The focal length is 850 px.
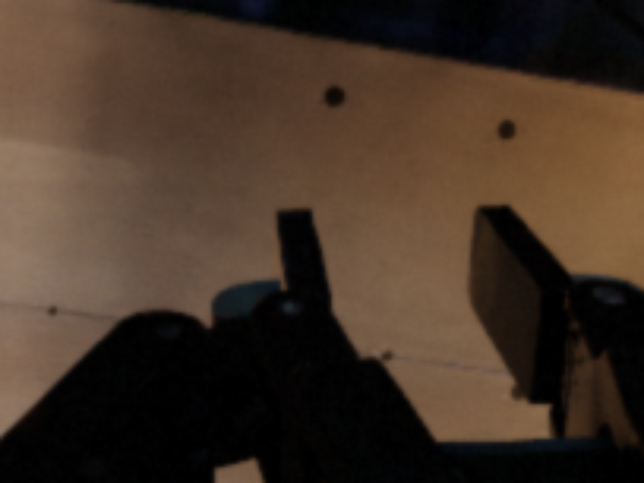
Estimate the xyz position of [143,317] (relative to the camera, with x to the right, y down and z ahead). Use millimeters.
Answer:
(-26, 11, 124)

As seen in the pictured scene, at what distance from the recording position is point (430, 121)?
15.14 inches

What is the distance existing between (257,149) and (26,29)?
0.111 m

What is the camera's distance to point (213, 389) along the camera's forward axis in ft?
0.399

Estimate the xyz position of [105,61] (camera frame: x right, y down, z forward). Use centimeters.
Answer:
(-9.3, -7.7, 35.5)

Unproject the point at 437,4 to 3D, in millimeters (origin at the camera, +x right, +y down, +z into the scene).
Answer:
(164, -341, 1223)

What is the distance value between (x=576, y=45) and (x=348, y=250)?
989 mm

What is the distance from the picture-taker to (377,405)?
99 millimetres

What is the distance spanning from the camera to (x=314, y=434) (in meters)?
0.098

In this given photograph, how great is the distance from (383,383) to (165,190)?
0.943ft

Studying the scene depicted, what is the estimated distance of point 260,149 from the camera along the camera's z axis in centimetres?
37.7

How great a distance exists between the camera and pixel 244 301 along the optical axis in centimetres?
14.1

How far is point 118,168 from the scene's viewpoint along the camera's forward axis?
1.215ft

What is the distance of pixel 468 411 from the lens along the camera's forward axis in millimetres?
433

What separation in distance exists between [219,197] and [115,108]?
6.1 cm

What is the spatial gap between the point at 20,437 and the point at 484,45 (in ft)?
4.017

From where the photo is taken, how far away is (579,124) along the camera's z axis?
395 mm
